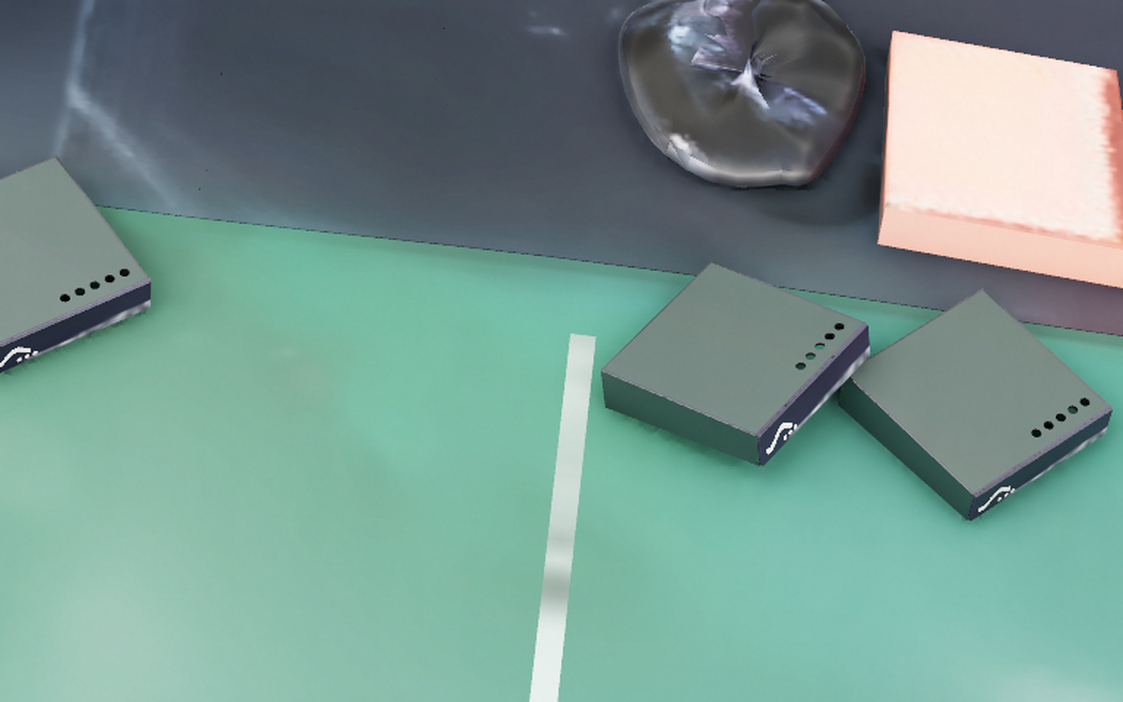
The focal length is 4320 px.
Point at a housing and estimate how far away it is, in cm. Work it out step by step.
Location: (723, 360)
Edges: (643, 328), (825, 401)
Apparent span = sqrt((825 - 643)^2 + (401 - 328)^2) = 196 px
Actual span: about 11.2 cm
Depth = focal length * actual span / apparent span = 4320 * 11.2 / 196 = 246.9 cm
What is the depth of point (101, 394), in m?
2.385
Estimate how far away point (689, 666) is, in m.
2.297
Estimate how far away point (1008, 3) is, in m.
2.646
